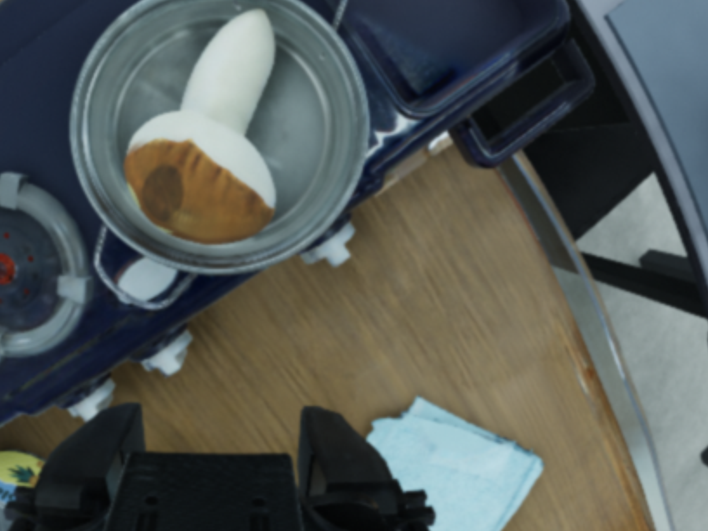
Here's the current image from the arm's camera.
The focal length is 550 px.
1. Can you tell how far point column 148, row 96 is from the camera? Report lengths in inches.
About 7.5 in.
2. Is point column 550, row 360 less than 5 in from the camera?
No
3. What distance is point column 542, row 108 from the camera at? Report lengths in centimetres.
Close to 24.2 cm.
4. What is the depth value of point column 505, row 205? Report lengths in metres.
Estimated at 0.290 m.
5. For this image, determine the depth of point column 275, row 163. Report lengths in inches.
Close to 8.1 in.
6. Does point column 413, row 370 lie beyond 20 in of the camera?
No
